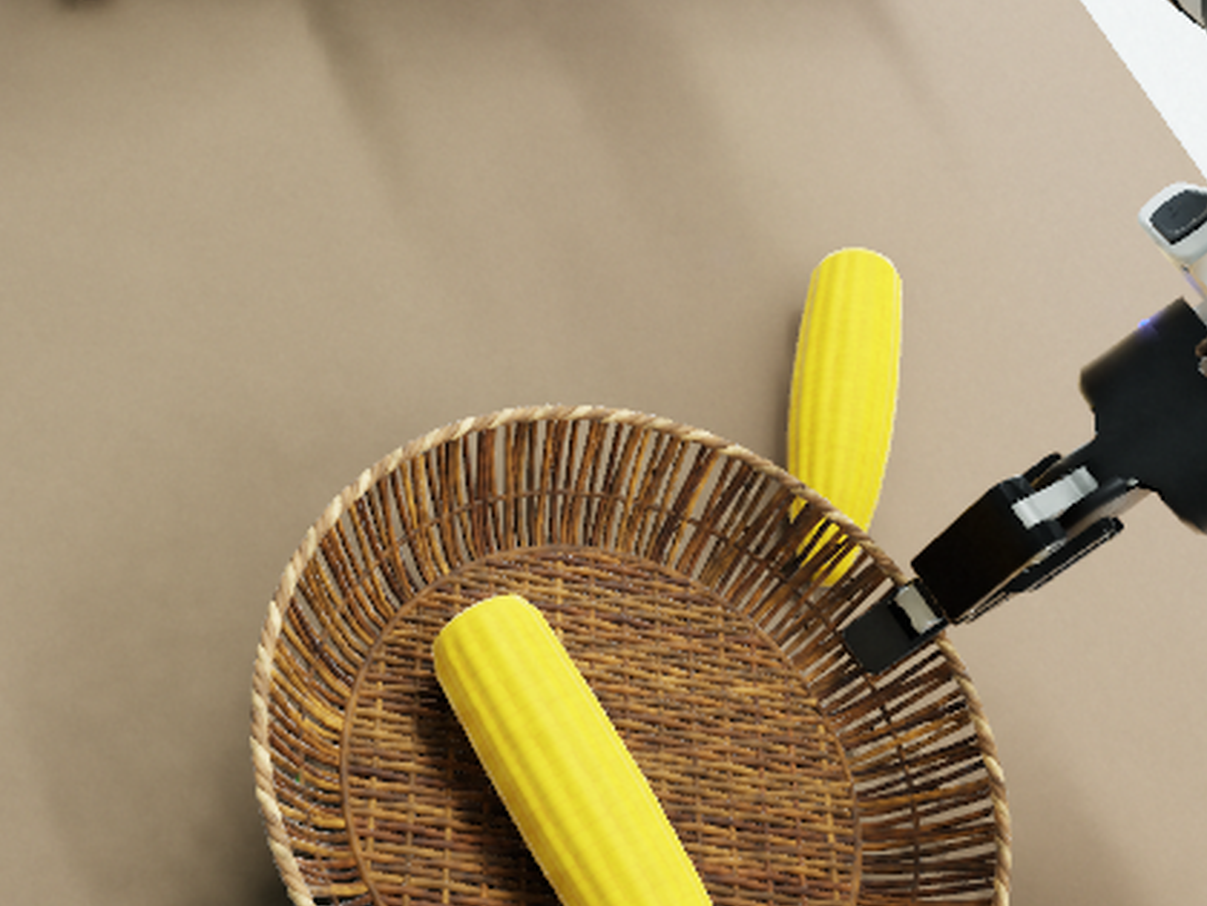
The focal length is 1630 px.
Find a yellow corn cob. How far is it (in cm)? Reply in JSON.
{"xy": [829, 378], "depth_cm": 74.4}
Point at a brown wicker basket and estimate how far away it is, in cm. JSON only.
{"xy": [426, 852], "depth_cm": 55.2}
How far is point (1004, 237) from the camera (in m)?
0.900
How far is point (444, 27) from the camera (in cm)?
83.5
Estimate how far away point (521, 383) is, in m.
0.738
